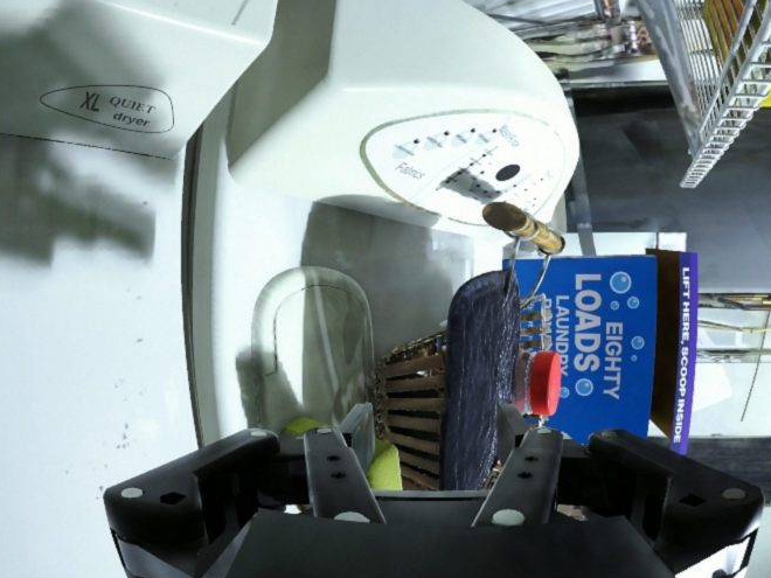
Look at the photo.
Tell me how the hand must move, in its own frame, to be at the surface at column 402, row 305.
The fingertips will meet the surface at column 402, row 305 after a gripper-frame move of 0.033 m to the left, 0.043 m up and 0.221 m forward.

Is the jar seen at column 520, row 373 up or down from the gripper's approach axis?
For pointing at the jar seen at column 520, row 373, the required vertical shift in the tool frame is down.

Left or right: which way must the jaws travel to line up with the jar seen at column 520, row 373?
The jar seen at column 520, row 373 lies to the gripper's right.

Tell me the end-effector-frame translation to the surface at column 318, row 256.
The TCP reaches the surface at column 318, row 256 after a tool-frame translation of 0.083 m to the left, 0.080 m up and 0.120 m forward.

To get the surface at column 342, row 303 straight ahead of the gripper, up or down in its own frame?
To aim directly at the surface at column 342, row 303, the end effector must shift, in its own frame, up.

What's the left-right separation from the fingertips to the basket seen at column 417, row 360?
Seen from the wrist camera, the basket seen at column 417, row 360 is offset from the fingertips by 0.014 m to the left.

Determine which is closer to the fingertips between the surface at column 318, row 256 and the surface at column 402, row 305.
Between the surface at column 318, row 256 and the surface at column 402, row 305, the closer to the fingers is the surface at column 318, row 256.

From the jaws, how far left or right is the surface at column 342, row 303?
Centering the tool tip on the surface at column 342, row 303 calls for a sideways translation of 0.070 m to the left.

